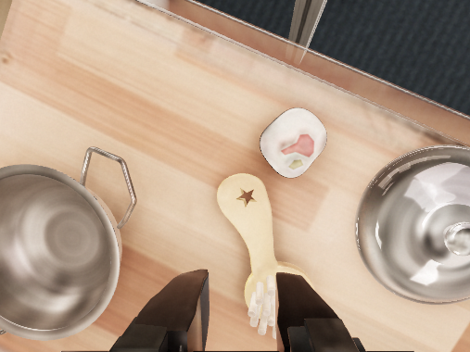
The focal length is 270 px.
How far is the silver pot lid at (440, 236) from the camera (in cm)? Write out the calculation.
Real size ≈ 8.8 cm
Edges: (440, 144), (440, 304)
Size in pixels = 304 - 144 = 160 px
Depth = focal length × real size / size in pixels = 270 × 8.8 / 160 = 14.8 cm
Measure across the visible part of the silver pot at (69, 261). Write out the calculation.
Real size ≈ 9.5 cm
Edges: (19, 337), (52, 168)
Size in pixels = √((52 - 19)² + (337 - 168)²) = 172 px
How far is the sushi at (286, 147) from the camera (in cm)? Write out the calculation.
Real size ≈ 3.2 cm
Edges: (269, 165), (317, 117)
Size in pixels = √((317 - 269)² + (165 - 117)²) = 68 px
Depth = focal length × real size / size in pixels = 270 × 3.2 / 68 = 12.7 cm
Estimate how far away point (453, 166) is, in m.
0.141
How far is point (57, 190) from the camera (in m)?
0.165
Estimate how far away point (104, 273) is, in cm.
16.8
